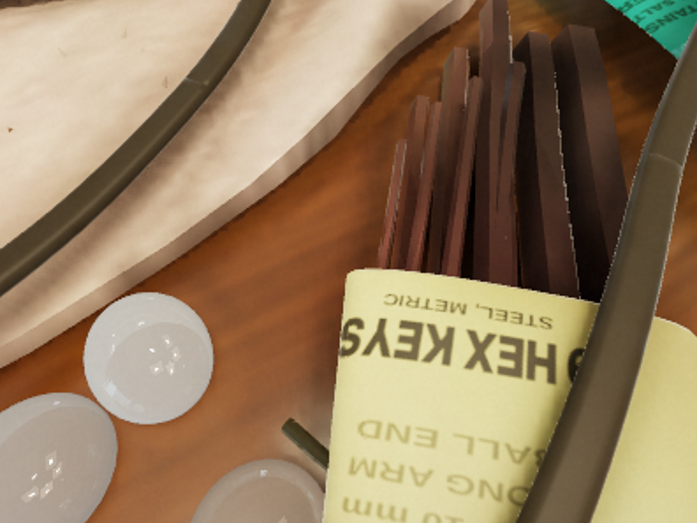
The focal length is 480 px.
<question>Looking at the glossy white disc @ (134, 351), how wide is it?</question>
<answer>1.9 centimetres</answer>
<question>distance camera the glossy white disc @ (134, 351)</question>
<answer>7.0 centimetres</answer>
